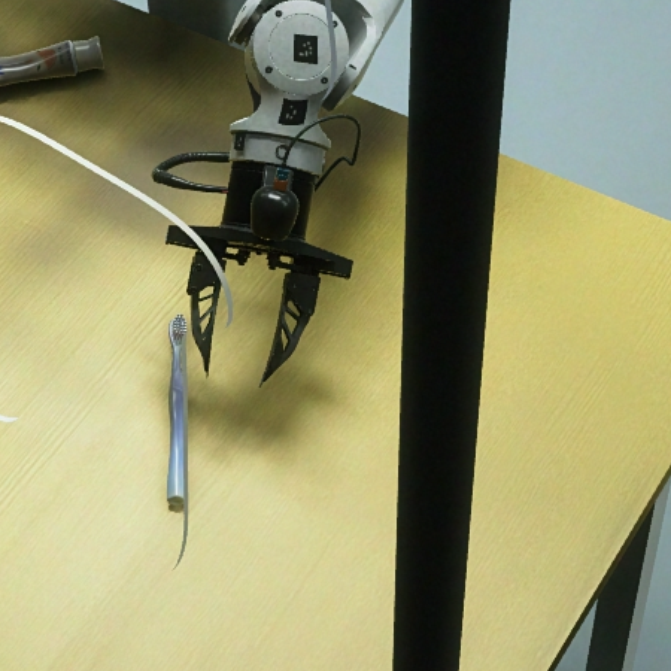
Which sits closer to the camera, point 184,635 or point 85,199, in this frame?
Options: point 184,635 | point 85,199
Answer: point 184,635
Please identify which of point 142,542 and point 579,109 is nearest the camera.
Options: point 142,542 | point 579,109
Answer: point 142,542
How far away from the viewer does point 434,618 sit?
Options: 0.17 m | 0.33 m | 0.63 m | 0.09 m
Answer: 0.63 m
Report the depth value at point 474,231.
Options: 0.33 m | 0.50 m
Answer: 0.50 m
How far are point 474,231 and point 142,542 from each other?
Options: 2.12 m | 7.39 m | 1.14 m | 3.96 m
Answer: 1.14 m
